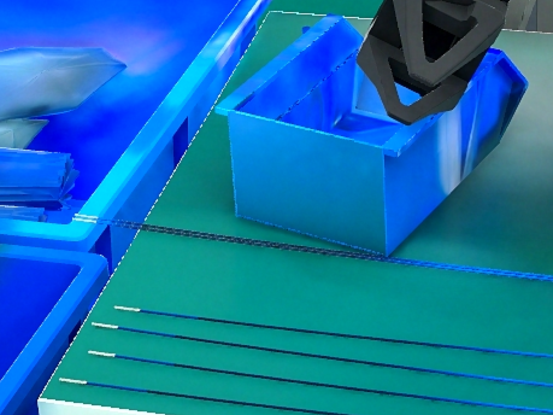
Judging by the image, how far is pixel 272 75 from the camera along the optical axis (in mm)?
1412

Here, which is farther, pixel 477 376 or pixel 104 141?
pixel 104 141

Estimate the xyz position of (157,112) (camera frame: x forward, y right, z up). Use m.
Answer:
(1.636, -0.090, 0.071)

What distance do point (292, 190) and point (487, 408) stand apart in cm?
22.3

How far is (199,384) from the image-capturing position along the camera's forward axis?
4.163 feet

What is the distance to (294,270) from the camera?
1363 mm

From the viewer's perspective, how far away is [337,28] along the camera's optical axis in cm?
147.3

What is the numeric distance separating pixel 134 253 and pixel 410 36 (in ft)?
0.83

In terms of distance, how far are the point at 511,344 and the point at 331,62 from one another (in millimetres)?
282

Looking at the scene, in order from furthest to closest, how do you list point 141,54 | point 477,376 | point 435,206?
point 141,54 > point 435,206 > point 477,376

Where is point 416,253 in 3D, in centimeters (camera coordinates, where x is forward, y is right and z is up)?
(137.1, 8.8, -2.9)

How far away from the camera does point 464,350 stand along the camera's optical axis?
4.206ft

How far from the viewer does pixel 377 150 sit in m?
1.33

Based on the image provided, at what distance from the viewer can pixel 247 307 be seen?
1333 millimetres

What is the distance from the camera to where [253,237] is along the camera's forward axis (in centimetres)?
139.8

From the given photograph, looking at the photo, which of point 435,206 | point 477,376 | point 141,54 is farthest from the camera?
point 141,54

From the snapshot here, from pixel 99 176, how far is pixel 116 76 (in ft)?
0.34

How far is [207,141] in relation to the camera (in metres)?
1.50

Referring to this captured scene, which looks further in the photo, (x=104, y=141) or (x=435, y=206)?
(x=104, y=141)

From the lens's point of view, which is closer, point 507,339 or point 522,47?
point 507,339

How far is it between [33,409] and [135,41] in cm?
53.2

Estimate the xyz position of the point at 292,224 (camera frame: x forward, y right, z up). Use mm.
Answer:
(1397, 10, -11)

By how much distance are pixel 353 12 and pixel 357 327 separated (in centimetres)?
99.3
